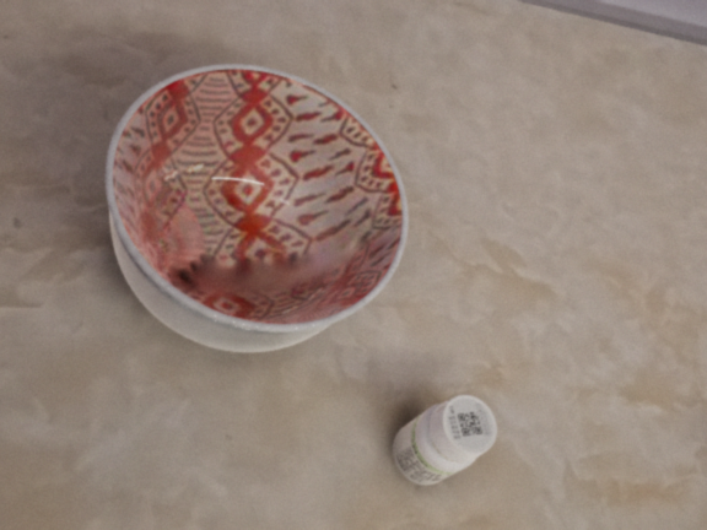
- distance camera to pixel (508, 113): 49.9cm
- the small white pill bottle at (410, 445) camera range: 35.4cm
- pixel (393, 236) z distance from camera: 33.8cm
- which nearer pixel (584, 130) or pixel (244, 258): Pixel (244, 258)
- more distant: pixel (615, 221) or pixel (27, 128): Pixel (615, 221)
